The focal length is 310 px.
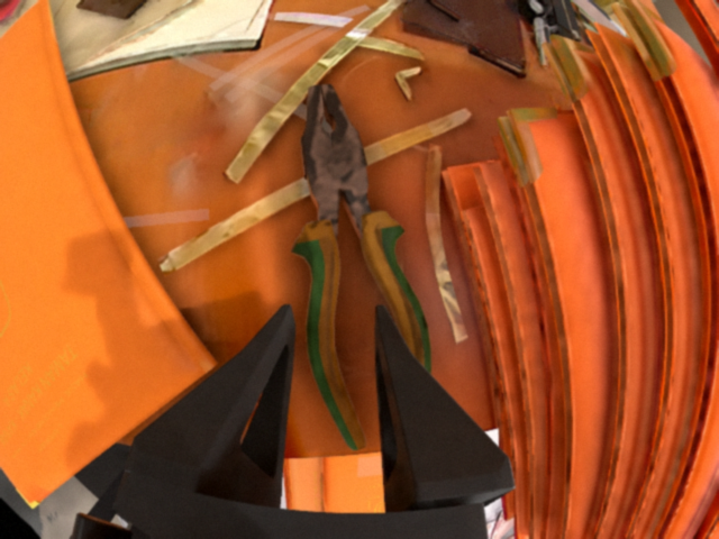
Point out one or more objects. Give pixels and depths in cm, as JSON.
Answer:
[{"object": "long yellowish strip", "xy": [184, 252], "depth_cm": 13.1}, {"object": "pale yellow strips", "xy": [293, 94], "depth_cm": 13.8}, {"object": "green handled pliers", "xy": [337, 149], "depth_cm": 13.2}]

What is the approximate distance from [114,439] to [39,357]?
60 millimetres

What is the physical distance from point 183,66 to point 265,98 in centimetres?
5.8

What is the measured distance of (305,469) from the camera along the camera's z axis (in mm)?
423

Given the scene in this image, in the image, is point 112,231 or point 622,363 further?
point 112,231

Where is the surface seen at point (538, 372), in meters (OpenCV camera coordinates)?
(0.078, 0.045, 0.116)

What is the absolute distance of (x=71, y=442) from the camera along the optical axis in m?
0.101

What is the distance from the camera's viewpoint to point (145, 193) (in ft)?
0.420

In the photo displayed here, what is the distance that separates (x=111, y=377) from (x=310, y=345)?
100 mm

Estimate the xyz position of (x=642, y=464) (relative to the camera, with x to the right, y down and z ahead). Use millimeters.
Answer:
(106, 73, 65)

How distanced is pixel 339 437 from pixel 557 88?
28.1 cm

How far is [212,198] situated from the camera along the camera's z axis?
0.135 meters

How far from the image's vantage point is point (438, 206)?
0.503ft

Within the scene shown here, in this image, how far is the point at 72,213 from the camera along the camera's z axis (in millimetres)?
104

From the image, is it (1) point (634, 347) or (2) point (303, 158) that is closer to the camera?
(1) point (634, 347)

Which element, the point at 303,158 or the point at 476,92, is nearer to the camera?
the point at 303,158

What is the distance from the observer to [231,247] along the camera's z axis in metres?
0.137

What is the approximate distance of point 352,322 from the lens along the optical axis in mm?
147
